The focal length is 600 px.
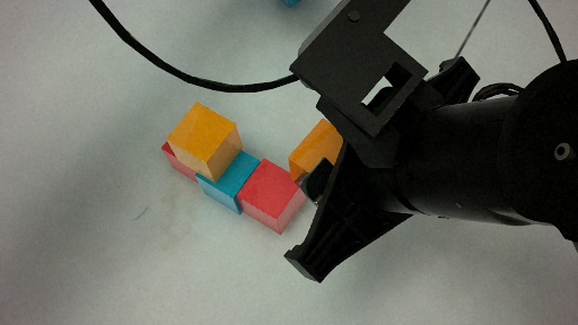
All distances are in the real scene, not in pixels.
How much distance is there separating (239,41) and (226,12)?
3.9 cm

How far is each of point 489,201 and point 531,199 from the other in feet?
0.125

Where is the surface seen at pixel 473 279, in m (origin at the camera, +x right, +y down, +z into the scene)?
(0.147, 0.093, 0.479)

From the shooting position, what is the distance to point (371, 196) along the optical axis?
0.335 metres

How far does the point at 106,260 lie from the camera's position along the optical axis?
0.509 meters

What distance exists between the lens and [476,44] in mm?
574

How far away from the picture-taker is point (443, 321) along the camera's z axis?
1.533 ft

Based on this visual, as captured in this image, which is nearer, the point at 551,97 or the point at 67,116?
the point at 551,97

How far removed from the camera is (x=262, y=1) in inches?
24.26

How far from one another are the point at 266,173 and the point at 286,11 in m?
0.201

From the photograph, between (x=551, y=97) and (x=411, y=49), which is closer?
(x=551, y=97)

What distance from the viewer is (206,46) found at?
59.7cm

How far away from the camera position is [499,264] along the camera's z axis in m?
0.483

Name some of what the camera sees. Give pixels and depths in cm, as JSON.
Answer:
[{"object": "orange block", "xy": [207, 146], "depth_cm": 45.9}, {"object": "blue block", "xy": [224, 187], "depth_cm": 48.7}]

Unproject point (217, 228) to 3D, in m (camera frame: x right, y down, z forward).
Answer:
(-0.061, 0.056, 0.514)

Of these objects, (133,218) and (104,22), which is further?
(104,22)

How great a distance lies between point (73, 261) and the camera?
1.677 ft
